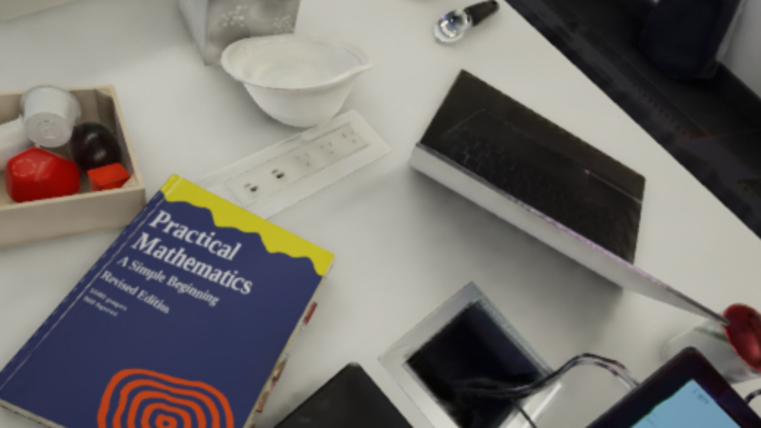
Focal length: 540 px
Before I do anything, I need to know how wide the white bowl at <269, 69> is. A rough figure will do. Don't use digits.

Thirteen centimetres.

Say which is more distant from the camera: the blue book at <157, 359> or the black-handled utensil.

The black-handled utensil.

